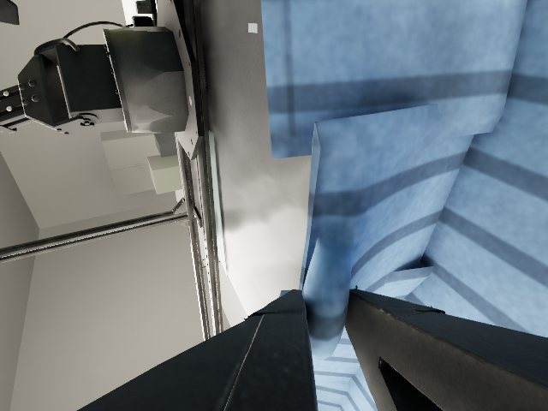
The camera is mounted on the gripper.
In this image, the depth of the spot at pixel 259,199 is roughly 33 centimeters.
The distance between the lens and the spot at pixel 225,182 is 44 centimeters.
Along the camera's viewing axis, the spot at pixel 547,69 is 9 centimeters out.
The camera sees the spot at pixel 385,297 at a depth of 8 centimeters.
Measured from the camera, the spot at pixel 317,28 is 8 centimeters away.
Between the spot at pixel 385,297 and the spot at pixel 397,269, the distance is 6 centimeters.
In this image, the depth of the spot at pixel 397,269 is roughly 13 centimeters.
